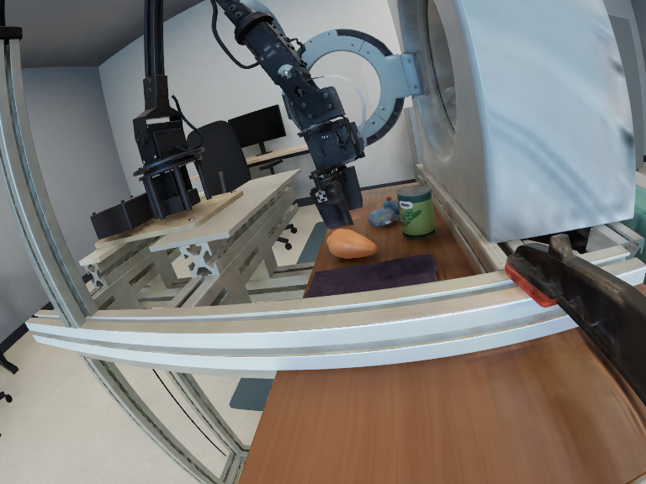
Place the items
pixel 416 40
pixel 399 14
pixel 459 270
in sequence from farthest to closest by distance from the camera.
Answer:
1. pixel 416 40
2. pixel 399 14
3. pixel 459 270

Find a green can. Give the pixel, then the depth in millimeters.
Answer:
[413, 213], 337 millimeters

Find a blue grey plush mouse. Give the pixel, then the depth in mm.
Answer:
[390, 208], 427 mm

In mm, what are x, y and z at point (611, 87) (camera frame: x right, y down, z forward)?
(241, -129, 142)

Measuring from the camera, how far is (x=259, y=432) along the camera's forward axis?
0.509 feet

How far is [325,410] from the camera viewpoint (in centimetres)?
16.3

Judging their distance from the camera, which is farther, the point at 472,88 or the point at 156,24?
the point at 156,24

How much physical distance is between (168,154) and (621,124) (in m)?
0.487

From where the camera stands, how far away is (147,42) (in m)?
0.282

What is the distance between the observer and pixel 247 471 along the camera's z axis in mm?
129

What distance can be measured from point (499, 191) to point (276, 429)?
228mm

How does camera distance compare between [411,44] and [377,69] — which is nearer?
[411,44]

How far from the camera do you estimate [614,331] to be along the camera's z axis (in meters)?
0.087

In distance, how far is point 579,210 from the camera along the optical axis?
192mm

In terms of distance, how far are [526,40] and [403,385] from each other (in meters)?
0.258

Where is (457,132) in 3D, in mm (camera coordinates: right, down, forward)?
(129, -105, 256)

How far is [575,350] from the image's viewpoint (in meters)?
0.139

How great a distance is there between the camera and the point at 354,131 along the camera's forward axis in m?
0.288

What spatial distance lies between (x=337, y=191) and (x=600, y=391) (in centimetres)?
27.0

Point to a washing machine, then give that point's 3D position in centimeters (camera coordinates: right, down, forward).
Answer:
(499, 162), at (13.2, -5.9, 19.3)

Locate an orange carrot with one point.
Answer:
(345, 249)
